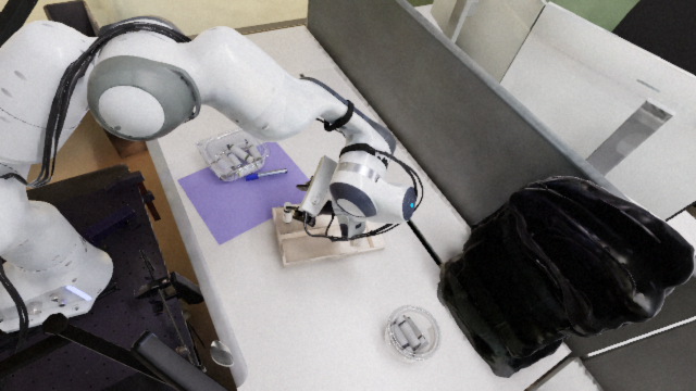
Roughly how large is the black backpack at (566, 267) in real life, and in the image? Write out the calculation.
Real size ≈ 49.2 cm
Endpoints: (469, 343), (643, 208)
Apparent size = √((643 - 469)² + (343 - 208)²) = 220 px
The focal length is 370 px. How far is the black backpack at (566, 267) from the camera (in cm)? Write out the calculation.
Distance from the camera = focal length × real size / apparent size = 370 × 49.2 / 220 = 82.7 cm
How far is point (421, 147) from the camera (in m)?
1.23
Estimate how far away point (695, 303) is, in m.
0.68
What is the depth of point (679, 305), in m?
0.70
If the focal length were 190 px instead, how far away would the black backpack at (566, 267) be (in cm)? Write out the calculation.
Distance from the camera = focal length × real size / apparent size = 190 × 49.2 / 220 = 42.5 cm
